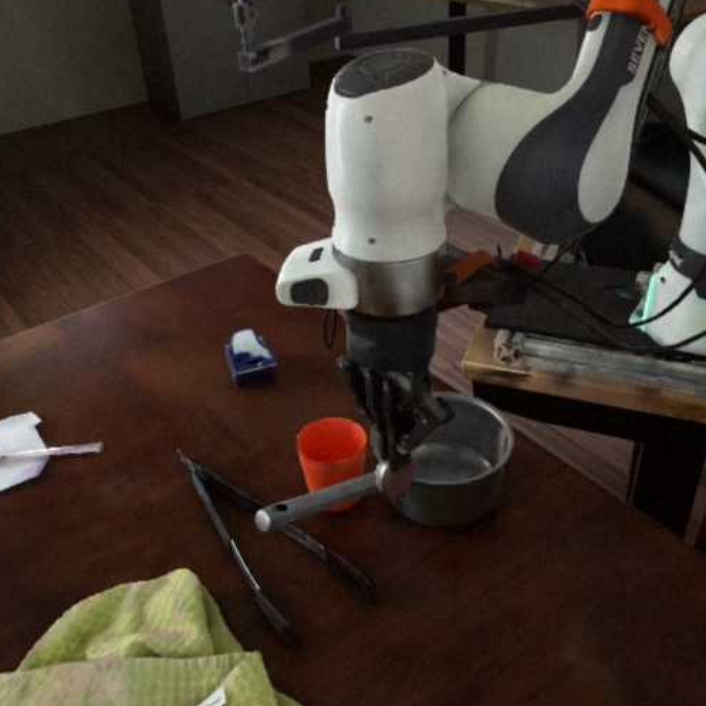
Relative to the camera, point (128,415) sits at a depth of 103.9 centimeters.
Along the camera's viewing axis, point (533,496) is 87.6 centimeters out.
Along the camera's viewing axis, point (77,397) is 108.0 centimeters out.
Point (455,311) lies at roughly 265.6 centimeters from the camera.
